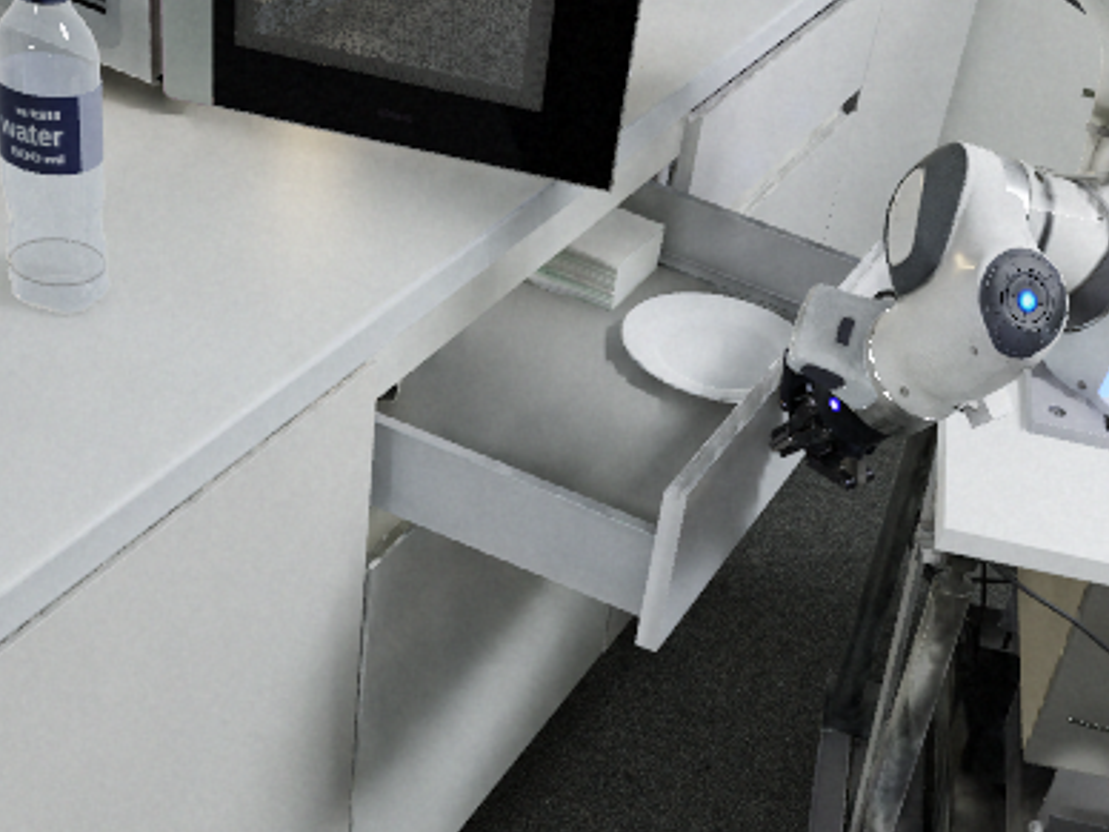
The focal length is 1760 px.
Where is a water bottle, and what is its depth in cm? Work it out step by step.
Pixel: (30, 70)
Edges: (43, 5), (56, 311)
Apparent span = √((56 − 43)² + (311 − 5)²) = 306 px
Real span ≈ 19.7 cm
Depth = focal length × real span ÷ apparent span = 1760 × 19.7 ÷ 306 = 113.3 cm
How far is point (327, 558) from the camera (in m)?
1.352
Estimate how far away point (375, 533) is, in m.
1.460
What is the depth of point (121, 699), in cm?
114.4
